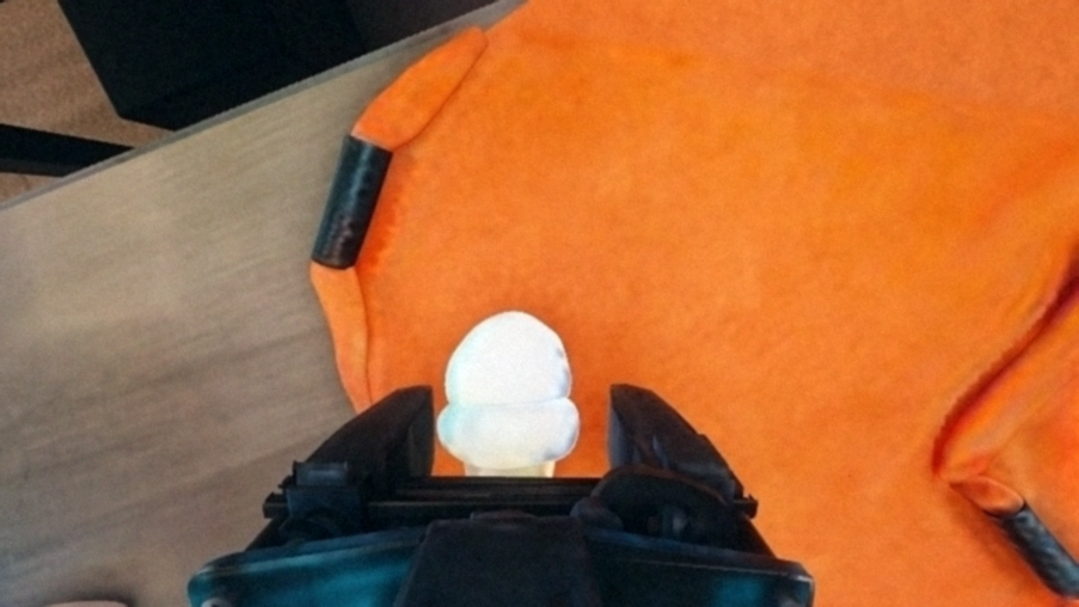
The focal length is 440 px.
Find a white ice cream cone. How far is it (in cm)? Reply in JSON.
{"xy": [491, 415], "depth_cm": 11.5}
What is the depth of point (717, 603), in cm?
7.2
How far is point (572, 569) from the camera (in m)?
0.062
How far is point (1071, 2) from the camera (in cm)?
13.2
